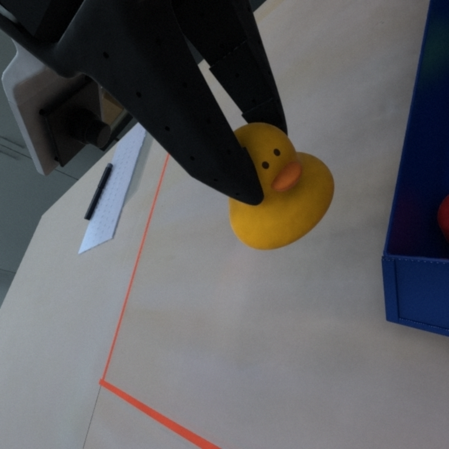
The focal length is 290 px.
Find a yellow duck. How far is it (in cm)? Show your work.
Position in the image: (297, 189)
Edge pixels: (277, 248), (285, 134)
Size in pixels = √((285 − 277)² + (248 − 134)²) = 114 px
Physical size ≈ 4.0 cm
Depth = focal length × physical size ÷ size in pixels = 290 × 4.0 ÷ 114 = 10.2 cm
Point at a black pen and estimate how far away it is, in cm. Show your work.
Position in the image: (106, 172)
Edge pixels: (86, 219), (111, 163)
Size in pixels = √((111 − 86)² + (219 − 163)²) = 61 px
Physical size ≈ 13.8 cm
Depth = focal length × physical size ÷ size in pixels = 290 × 13.8 ÷ 61 = 65.6 cm
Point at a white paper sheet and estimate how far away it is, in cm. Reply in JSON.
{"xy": [100, 231], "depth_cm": 54.9}
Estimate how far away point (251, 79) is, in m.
0.10
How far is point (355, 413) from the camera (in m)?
0.13
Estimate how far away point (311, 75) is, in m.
0.26
